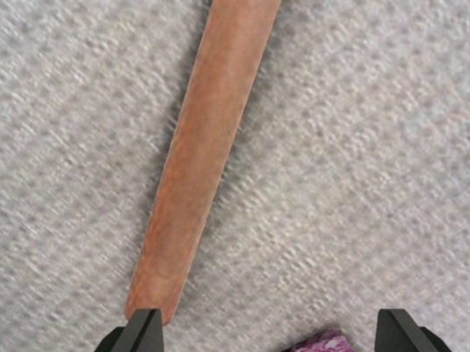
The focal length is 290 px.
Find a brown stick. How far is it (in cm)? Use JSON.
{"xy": [223, 60], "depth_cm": 10.8}
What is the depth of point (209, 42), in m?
0.109
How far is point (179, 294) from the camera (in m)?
0.139
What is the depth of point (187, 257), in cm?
13.2
